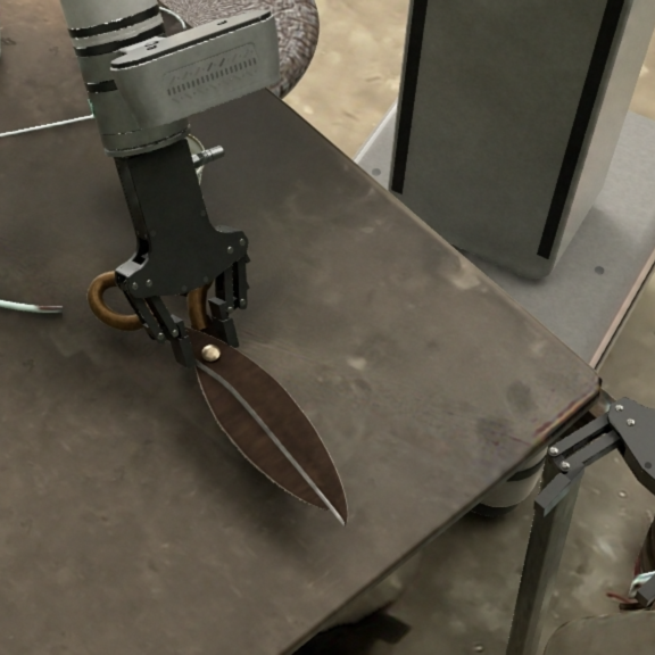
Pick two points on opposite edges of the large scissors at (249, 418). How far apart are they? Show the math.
Physical size ~ 4.9 cm
Opposite edges: (226, 435), (288, 392)
Apparent size = sqrt((288 - 226)**2 + (435 - 392)**2) = 75 px
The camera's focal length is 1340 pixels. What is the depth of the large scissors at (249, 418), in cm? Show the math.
Depth = focal length * physical size / apparent size = 1340 * 4.9 / 75 = 87.5 cm
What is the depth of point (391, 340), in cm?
94.5
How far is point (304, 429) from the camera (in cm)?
85.8
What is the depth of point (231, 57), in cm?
74.7
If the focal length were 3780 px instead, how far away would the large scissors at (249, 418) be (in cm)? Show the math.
Depth = focal length * physical size / apparent size = 3780 * 4.9 / 75 = 247.0 cm
